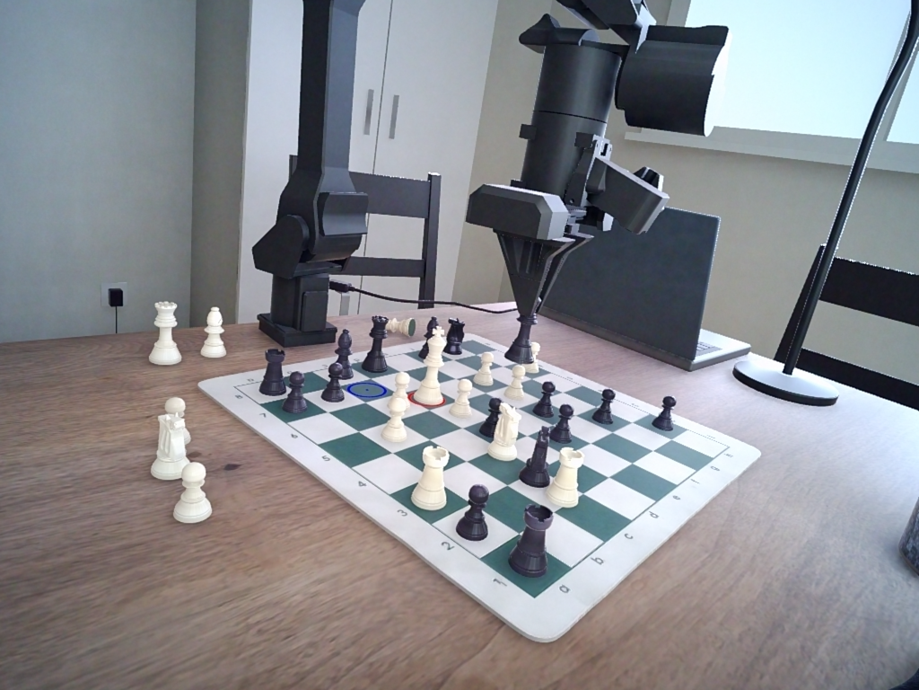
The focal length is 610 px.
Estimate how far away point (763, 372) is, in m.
0.75
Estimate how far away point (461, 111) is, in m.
2.23
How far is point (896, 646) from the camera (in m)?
0.33
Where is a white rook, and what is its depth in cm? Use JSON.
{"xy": [433, 485], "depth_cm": 37.9}
